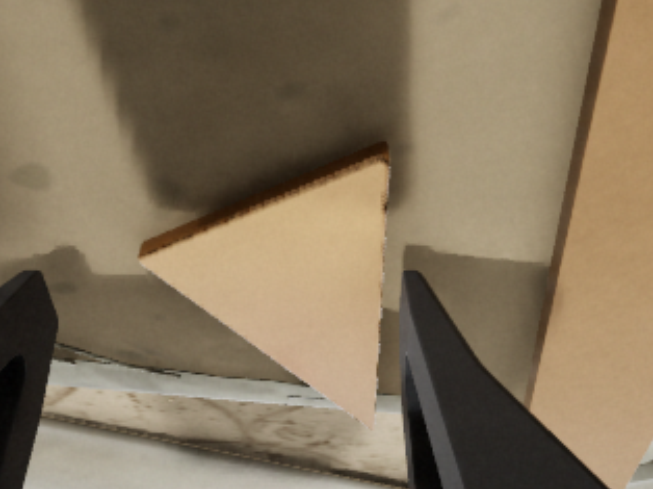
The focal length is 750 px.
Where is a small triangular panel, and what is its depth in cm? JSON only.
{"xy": [290, 250], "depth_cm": 13.9}
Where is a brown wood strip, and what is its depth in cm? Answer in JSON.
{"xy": [645, 288], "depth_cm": 14.6}
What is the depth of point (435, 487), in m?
0.12
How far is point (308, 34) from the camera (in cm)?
10.5
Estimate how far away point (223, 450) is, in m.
0.40
